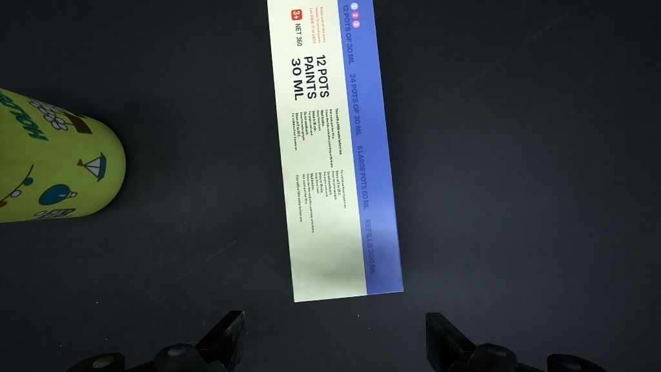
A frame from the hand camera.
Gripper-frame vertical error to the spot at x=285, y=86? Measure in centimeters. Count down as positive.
-14.1

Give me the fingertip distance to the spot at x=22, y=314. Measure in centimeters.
27.1

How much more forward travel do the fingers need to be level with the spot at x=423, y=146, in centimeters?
7.0

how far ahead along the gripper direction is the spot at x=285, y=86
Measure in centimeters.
2.8

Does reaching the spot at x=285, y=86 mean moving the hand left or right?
left

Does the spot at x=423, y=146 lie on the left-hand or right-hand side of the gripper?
right

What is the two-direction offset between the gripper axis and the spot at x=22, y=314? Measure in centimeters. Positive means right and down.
(-25.6, 2.8)

